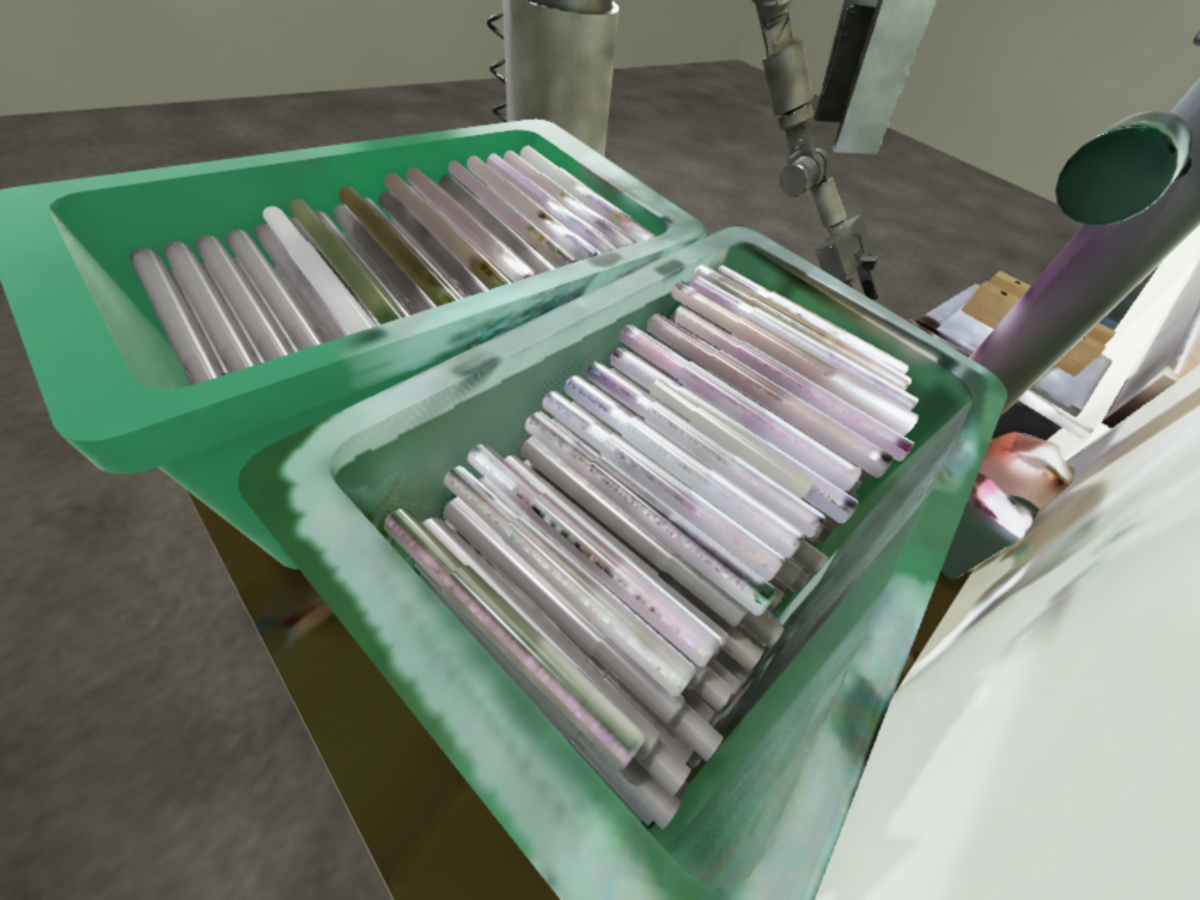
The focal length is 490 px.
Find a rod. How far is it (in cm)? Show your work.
Position in the image: (678, 616)
Opposite edges: (470, 451), (712, 654)
Size in pixels = sqrt((712 - 470)^2 + (654 - 451)^2) = 316 px
Real size ≈ 12.6 cm
Depth = focal length * real size / size in pixels = 490 * 12.6 / 316 = 19.5 cm
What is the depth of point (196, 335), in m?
0.229
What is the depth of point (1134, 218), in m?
0.204
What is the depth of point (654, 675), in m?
0.171
